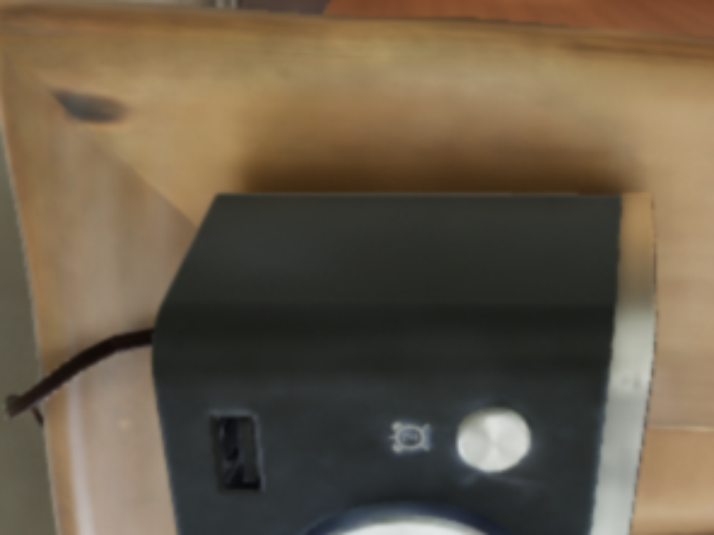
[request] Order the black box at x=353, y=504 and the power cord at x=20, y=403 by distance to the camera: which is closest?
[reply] Closer: the black box
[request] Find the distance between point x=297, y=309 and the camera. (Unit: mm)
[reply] Its depth is about 120 millimetres.
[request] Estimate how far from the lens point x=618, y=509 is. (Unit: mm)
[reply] Looks like 123 millimetres.
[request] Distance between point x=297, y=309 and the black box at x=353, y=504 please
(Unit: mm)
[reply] They're about 31 millimetres apart.
